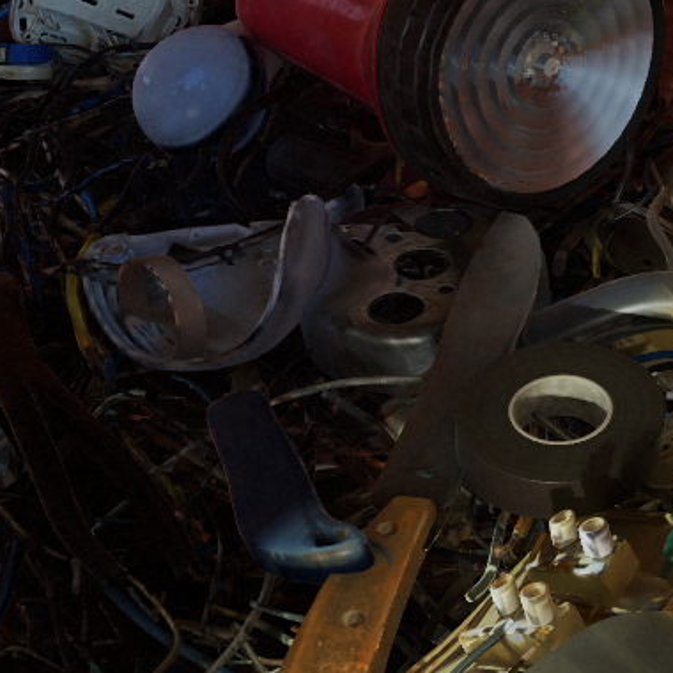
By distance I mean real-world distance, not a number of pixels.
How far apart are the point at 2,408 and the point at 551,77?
0.834 feet

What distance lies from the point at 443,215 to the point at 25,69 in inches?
11.28

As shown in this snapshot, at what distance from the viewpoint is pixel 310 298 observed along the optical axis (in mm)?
777

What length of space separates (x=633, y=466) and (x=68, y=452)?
0.245 metres

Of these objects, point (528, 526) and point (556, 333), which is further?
point (556, 333)

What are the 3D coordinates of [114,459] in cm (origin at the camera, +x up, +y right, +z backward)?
(-4.6, -8.3, -74.1)

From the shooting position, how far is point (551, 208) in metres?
0.851

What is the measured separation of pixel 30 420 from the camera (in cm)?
74.7

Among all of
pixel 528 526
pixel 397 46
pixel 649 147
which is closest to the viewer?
pixel 528 526

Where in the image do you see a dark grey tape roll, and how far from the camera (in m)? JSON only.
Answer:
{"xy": [617, 381], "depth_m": 0.678}

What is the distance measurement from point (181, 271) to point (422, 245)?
3.87 inches

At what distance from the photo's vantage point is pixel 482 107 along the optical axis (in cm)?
77.8

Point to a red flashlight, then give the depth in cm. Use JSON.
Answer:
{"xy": [487, 66], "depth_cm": 77.7}

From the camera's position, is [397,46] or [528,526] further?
[397,46]

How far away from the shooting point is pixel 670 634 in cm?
56.1

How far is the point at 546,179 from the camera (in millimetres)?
804

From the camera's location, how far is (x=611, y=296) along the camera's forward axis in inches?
28.44

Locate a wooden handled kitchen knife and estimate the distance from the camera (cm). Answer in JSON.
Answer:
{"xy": [326, 654], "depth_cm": 61.1}

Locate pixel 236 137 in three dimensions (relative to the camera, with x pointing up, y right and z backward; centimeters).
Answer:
(9.2, -4.6, -91.6)

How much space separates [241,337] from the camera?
820 mm
